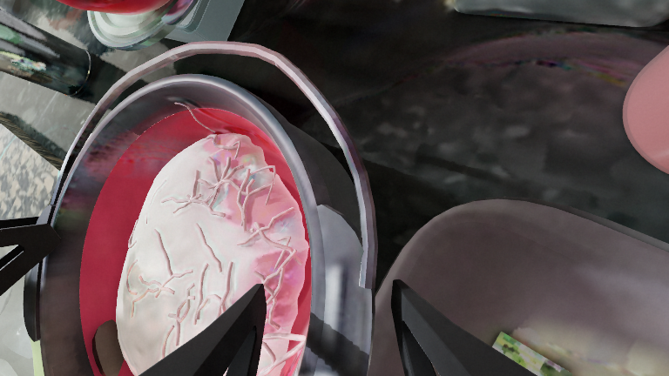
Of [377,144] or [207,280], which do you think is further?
[377,144]

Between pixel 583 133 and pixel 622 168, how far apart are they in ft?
0.09

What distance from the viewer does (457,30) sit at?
0.20 m

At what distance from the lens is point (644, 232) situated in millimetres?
149

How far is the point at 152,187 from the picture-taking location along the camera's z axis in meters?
0.18

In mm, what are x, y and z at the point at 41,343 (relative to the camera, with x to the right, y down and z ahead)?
(-187, 99, 166)

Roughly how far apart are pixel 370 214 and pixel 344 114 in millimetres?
150

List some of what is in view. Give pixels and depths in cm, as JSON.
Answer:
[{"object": "blow torch", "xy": [67, 73], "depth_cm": 35.2}]

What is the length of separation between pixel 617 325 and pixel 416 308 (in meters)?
0.33

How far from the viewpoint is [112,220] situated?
203mm

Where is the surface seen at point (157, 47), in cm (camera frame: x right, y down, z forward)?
(-22.3, -17.7, 32.8)

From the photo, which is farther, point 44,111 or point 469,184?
point 44,111

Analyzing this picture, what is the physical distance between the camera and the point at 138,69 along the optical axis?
161mm

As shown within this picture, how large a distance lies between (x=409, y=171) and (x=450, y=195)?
34 mm

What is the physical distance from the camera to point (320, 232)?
0.10m

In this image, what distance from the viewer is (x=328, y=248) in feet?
0.32

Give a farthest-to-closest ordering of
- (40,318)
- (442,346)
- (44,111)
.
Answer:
(44,111), (40,318), (442,346)

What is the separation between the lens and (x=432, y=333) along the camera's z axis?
0.220 ft
